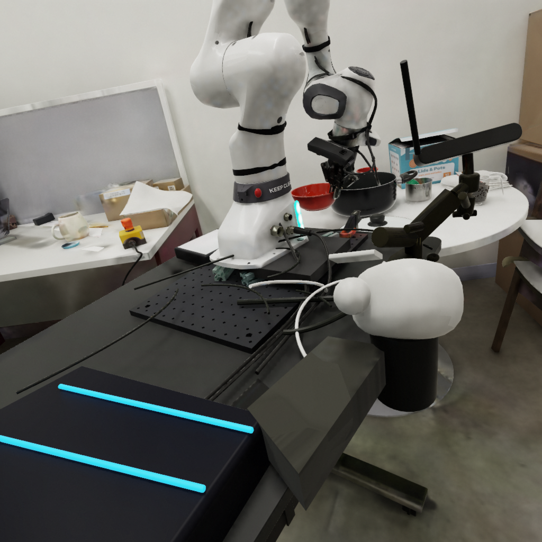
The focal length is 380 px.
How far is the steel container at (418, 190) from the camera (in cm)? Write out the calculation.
Physical size ≈ 8.9 cm
Endpoints: (405, 190), (431, 190)
Size in the image = 431 - 405 = 26 px
Distance from the camera = focal length · physical size / size in the image = 380 · 8.9 / 26 = 130.1 cm
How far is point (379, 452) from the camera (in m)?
1.318
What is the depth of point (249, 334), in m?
0.597
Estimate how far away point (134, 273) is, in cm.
229.2
